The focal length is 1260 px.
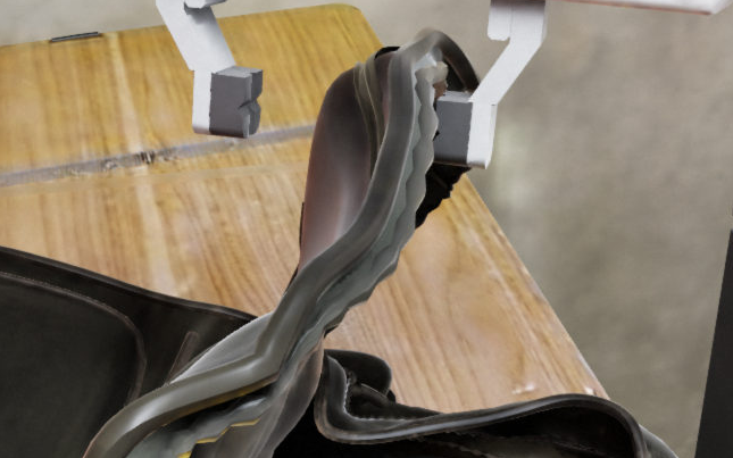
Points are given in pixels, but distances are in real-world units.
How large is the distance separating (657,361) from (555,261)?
0.720 feet

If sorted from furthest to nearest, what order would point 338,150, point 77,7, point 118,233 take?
point 77,7 → point 118,233 → point 338,150

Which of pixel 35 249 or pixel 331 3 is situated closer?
pixel 35 249

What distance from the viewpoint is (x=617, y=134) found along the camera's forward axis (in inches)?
50.67

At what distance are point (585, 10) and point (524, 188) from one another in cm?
19.7

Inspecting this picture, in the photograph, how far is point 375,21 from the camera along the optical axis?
1151mm

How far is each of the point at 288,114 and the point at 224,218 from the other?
14.8 centimetres

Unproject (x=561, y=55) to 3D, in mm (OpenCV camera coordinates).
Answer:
(190, -169, 1220)

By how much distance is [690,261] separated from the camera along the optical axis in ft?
4.610

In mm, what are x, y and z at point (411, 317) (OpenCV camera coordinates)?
(27, 53, 748)

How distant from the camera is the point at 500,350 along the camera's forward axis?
0.720 metres

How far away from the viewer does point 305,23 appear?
109.8cm

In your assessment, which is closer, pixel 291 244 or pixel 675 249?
pixel 291 244

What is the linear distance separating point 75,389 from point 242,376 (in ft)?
0.850

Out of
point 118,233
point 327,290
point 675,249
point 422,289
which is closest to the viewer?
point 327,290

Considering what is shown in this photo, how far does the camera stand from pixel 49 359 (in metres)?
0.453

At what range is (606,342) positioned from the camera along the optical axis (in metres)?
1.438

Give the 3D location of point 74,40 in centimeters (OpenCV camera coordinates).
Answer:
(-25.0, -16.1, 108.2)

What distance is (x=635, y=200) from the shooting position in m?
1.339

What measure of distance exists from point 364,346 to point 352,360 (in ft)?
0.571

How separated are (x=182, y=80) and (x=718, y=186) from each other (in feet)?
2.085

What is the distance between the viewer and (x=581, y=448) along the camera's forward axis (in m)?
0.532

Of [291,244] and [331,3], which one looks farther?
[331,3]
